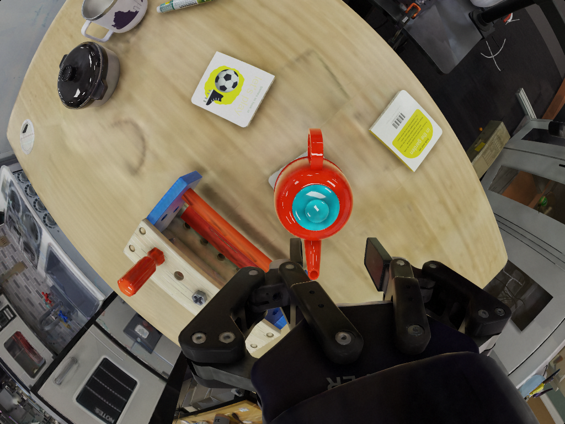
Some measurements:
[request] Report the depth value at the grey pot located at (x=113, y=61). I need it in mm.
[reply] 292 millimetres
[request] Please tell me the depth of the red teapot located at (x=326, y=172) as seen from the camera. I need it in mm.
[reply] 276 millimetres
[request] depth of the white drink container located at (x=102, y=14)
I need it in mm.
[reply] 206 millimetres
[request] Which one's further back, the teal teapot lid located at (x=321, y=199) or the white book located at (x=397, y=129)?
[reply] The white book
[request] How far is the spot at pixel (x=383, y=356) from where the picture was taken, in mm?
[reply] 65 millimetres
[request] Does the spot at pixel (x=370, y=217) lie farther from the camera than the red toy screwdriver handle located at (x=142, y=267)? Return a boolean.
[reply] True
[request] Give me the range from the camera to the spot at pixel (x=405, y=208). I need it in mm.
[reply] 378 millimetres
